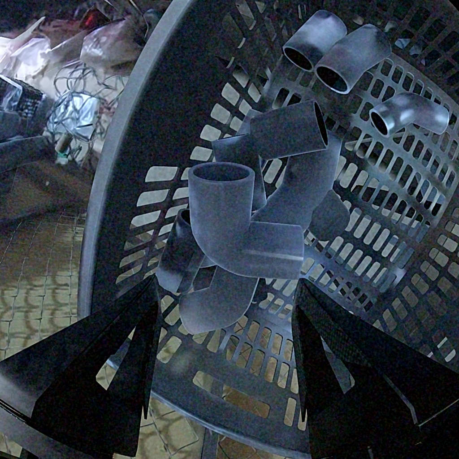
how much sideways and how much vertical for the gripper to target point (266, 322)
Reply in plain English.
The move is 5.2 centimeters to the right and 18.3 centimeters down.
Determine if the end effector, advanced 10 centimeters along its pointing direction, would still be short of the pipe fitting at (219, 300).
no
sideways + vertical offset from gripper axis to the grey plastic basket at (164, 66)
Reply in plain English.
3.1 centimeters to the left and 9.9 centimeters up.
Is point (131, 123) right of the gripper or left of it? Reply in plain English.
From what I can see, left.
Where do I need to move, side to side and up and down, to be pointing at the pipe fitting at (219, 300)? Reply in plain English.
0.8 centimeters to the left and 8.8 centimeters down, then it's aligned.
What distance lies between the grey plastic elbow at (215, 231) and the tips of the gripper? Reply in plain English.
6.2 centimeters, roughly.
